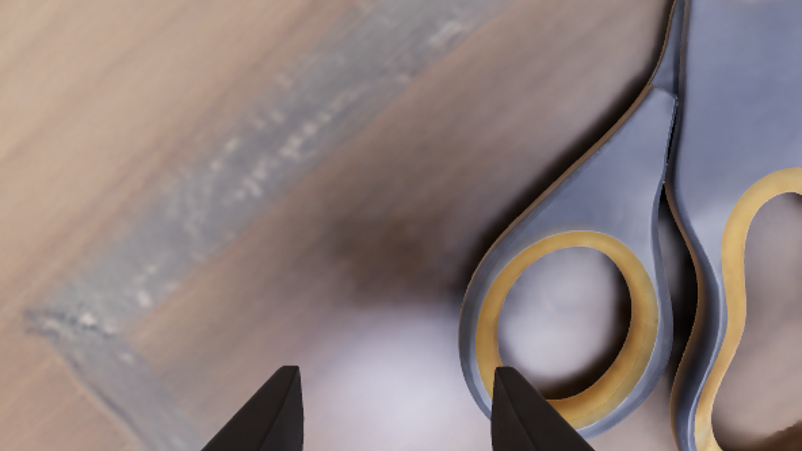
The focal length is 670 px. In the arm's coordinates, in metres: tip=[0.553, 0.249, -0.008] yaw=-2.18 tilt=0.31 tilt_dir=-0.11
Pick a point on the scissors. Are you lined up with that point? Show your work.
Scissors: at (740, 153)
Where the gripper would land: (424, 304)
Gap right in the image ≈ 0.059 m
Gap up in the image ≈ 0.038 m
Image right, in the arm's axes = (cos(yaw), sin(yaw)) = (cos(-2.18), sin(-2.18)) = (-0.572, -0.820)
Image up, in the arm's axes = (-sin(yaw), cos(yaw)) = (0.820, -0.572)
Move = gap right × image right + gap up × image up = 0.059 × (-0.572, -0.820) + 0.038 × (0.820, -0.572) = (-0.003, -0.070) m
New position = tip + move = (0.553, 0.249) + (-0.003, -0.070) = (0.550, 0.179) m
Distance to move = √((-0.003)² + (-0.070)²) = 0.070 m
Lined up (within 0.02 m)? 0.070 ≥ 0.02, so no
